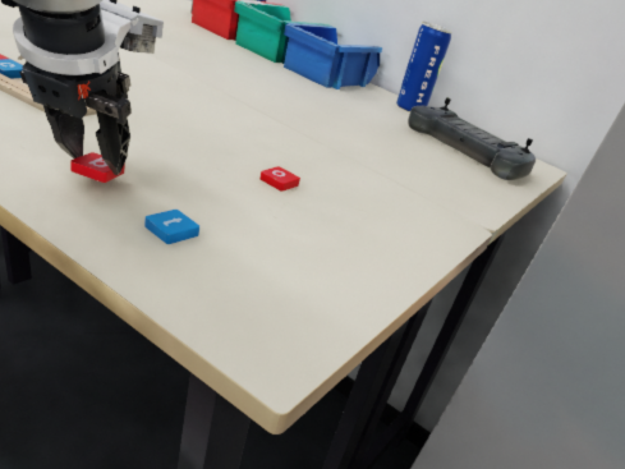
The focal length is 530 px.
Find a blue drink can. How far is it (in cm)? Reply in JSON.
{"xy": [417, 77], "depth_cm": 92.6}
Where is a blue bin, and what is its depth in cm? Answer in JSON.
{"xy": [322, 64], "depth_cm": 92.6}
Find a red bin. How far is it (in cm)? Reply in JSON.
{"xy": [221, 4], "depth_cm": 98.9}
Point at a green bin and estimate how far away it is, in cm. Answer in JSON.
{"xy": [265, 38], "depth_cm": 97.3}
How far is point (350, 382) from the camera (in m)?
1.401
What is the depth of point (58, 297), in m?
1.435
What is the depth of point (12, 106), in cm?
54.0
